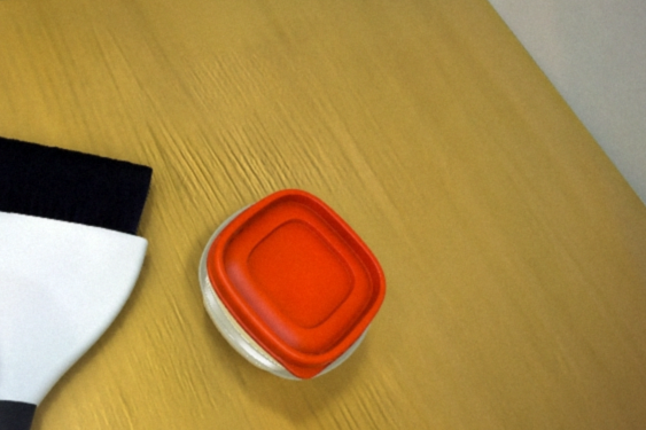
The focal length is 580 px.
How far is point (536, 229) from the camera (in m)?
0.609
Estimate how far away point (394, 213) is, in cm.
55.0
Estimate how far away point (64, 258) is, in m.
0.389
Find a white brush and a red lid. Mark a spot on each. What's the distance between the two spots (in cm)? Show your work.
White brush: pixel (55, 267), depth ≈ 38.4 cm
Red lid: pixel (334, 296), depth ≈ 39.0 cm
Difference in the image plane ≈ 18.7 cm
Depth difference = 39.0 - 38.4 = 0.6 cm
Distance = sqrt(difference in the image plane^2 + depth difference^2) = sqrt(18.7^2 + 0.6^2) = 18.7 cm
